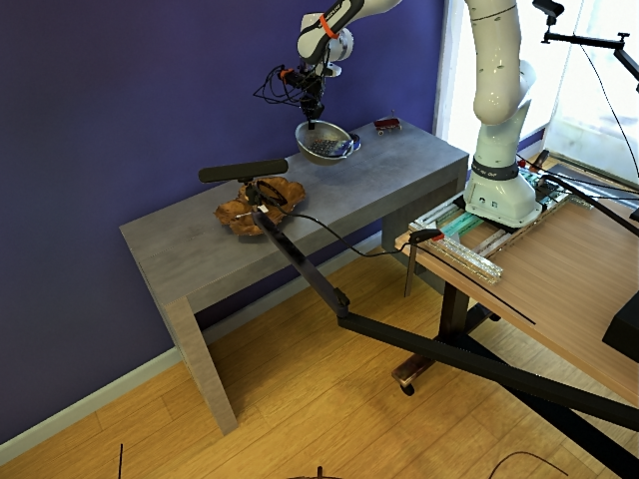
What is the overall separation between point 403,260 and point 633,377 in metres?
1.418

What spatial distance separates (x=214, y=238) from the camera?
145.9 cm

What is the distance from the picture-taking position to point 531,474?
1560 mm

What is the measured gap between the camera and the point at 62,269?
4.941ft

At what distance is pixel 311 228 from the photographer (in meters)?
1.458

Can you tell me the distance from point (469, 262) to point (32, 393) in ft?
5.233

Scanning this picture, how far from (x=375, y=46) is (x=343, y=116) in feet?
0.962

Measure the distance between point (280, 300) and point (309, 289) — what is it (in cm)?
15.8

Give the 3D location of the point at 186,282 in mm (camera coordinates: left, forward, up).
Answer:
(381, 1316, -124)

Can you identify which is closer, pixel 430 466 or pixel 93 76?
pixel 93 76

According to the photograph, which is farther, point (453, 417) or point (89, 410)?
point (89, 410)

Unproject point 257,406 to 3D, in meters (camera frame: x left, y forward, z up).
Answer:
(0.248, 1.832, -0.666)

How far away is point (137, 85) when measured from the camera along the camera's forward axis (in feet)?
4.450

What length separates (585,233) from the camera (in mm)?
1304

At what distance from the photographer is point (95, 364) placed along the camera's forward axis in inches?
70.10

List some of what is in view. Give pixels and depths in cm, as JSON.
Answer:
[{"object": "metal mixing bowl", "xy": [321, 127], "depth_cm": 158.3}]

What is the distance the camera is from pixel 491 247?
123.2 centimetres

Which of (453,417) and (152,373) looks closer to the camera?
(453,417)
